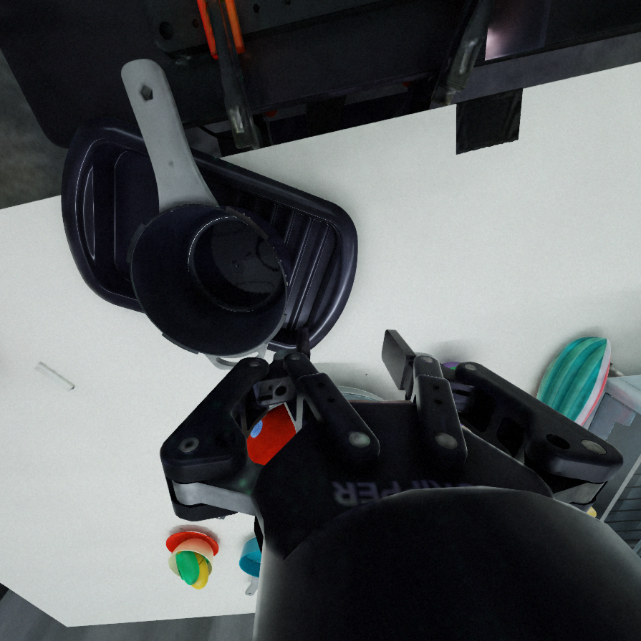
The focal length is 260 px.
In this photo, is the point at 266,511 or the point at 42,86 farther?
the point at 42,86

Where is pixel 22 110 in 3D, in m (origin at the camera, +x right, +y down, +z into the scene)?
(-0.945, -0.660, 0.830)

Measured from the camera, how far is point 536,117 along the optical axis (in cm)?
23.0

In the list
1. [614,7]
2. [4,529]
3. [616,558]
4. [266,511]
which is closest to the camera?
[616,558]

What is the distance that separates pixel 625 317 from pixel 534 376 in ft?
0.35

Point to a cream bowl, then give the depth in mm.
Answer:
(205, 551), 447 mm

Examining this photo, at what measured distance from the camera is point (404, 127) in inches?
9.01

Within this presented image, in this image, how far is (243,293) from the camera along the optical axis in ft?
0.90

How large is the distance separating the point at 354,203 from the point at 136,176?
0.20 metres

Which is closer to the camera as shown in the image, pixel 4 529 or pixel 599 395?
pixel 599 395

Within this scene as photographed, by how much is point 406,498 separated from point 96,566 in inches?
32.55

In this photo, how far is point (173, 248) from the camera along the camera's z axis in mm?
234

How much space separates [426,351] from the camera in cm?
31.7

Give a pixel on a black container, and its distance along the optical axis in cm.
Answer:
[198,260], 26.0 cm

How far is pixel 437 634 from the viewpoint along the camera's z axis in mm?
27

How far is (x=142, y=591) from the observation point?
1.819 feet

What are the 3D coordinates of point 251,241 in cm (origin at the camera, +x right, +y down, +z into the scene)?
(-6.7, -7.5, 25.4)

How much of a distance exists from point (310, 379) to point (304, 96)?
276 mm

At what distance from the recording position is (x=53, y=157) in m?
0.88
